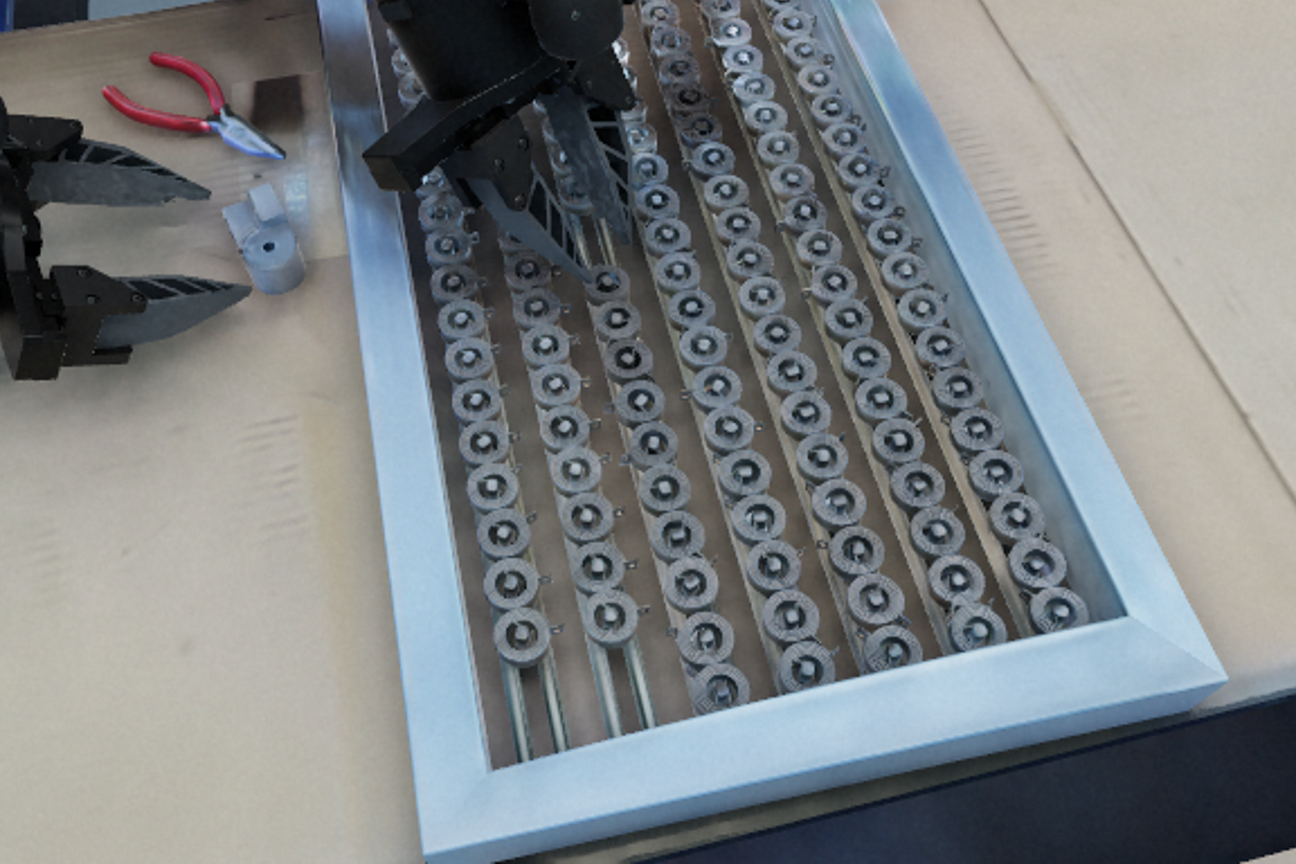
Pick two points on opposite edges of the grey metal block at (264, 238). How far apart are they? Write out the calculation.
Real size: about 5.0 cm
Edges: (248, 200), (287, 292)
Size in the image = sqrt((287 - 248)^2 + (292 - 200)^2) = 100 px
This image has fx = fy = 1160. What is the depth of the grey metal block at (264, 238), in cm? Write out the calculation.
Depth = focal length * real size / size in the image = 1160 * 5.0 / 100 = 58.0 cm
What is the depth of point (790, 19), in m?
0.630
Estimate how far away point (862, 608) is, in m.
0.447
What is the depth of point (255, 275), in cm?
55.0
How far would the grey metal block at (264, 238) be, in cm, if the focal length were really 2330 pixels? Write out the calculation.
Depth = focal length * real size / size in the image = 2330 * 5.0 / 100 = 116.5 cm
